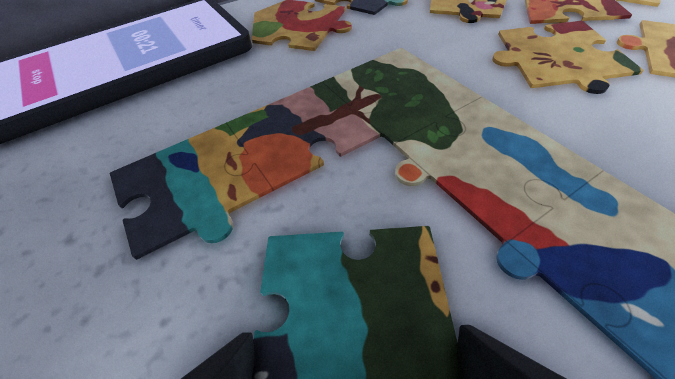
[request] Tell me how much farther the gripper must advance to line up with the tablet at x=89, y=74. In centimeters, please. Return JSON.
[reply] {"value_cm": 12.3}
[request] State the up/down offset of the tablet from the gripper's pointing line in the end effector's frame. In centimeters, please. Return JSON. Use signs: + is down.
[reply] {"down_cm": -7.9}
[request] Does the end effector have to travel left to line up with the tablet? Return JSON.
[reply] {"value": true}
